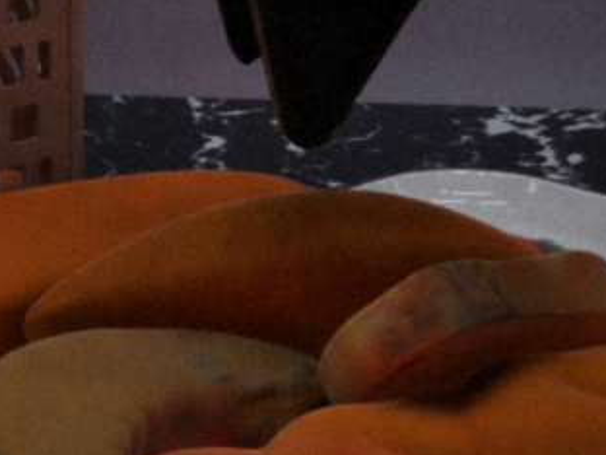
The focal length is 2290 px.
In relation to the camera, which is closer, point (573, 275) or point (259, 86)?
point (573, 275)

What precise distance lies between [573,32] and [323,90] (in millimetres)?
479

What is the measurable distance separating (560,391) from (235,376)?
84mm

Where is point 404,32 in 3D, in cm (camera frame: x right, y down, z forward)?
(4.7, -8.9, 105.0)

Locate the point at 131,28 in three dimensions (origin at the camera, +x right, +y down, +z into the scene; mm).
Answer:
(-79, -91, 1047)

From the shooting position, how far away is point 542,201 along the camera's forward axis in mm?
844

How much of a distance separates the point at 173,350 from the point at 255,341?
0.032 metres

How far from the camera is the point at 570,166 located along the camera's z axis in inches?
36.62

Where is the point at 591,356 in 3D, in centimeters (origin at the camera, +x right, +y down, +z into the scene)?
(7.5, 3.3, 59.6)

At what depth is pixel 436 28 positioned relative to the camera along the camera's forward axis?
104.9cm

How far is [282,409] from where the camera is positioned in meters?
0.599

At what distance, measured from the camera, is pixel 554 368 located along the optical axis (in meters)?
0.586

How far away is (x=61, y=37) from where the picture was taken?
2.562ft

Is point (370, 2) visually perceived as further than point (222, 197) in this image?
No

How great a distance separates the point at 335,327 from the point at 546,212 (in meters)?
0.226

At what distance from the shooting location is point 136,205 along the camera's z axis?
69.5cm

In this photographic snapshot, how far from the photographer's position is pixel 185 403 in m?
0.581

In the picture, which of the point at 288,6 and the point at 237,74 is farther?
the point at 237,74

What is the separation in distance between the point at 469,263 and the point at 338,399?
0.051 meters

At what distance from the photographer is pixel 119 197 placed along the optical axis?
27.54 inches

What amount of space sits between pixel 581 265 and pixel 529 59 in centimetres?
45.3

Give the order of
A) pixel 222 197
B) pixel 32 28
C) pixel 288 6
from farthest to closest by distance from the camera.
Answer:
pixel 32 28
pixel 222 197
pixel 288 6

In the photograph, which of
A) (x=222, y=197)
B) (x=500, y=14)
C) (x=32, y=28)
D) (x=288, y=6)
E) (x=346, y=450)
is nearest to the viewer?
(x=346, y=450)
